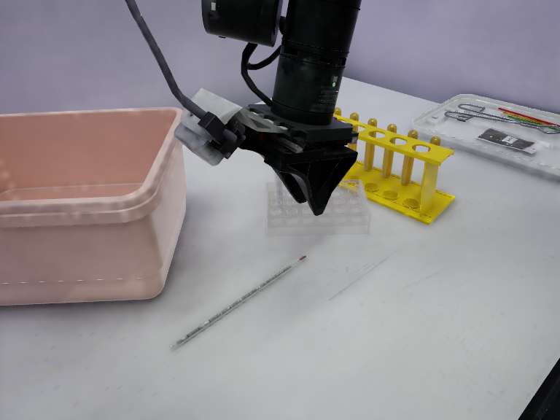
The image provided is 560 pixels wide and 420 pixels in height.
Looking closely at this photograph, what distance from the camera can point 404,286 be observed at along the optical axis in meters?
0.421

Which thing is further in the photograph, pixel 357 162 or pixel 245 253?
pixel 357 162

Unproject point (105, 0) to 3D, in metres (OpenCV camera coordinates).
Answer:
(-0.289, -0.347, 0.640)

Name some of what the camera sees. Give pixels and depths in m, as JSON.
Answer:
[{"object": "glass thermometer", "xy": [264, 283], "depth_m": 0.426}, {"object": "small bag", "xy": [496, 134], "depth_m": 0.662}, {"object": "yellow test tube rack", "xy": [408, 195], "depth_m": 0.552}]

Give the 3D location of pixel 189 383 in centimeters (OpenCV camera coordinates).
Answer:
(-8.0, 15.3, 34.1)

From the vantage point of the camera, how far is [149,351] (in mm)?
369

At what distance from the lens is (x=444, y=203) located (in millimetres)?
531

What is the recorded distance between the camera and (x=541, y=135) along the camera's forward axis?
0.660 meters

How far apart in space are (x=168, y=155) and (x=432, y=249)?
0.323 metres

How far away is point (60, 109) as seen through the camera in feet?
2.188

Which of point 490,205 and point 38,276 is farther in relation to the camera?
point 490,205

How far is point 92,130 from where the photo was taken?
0.493 m

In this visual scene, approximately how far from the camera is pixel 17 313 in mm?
414

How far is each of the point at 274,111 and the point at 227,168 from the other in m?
0.323

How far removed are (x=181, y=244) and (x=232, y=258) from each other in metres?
0.073

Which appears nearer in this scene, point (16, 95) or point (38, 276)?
point (38, 276)

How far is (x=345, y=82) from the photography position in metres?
0.977

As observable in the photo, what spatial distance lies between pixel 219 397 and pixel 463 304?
25.8 cm
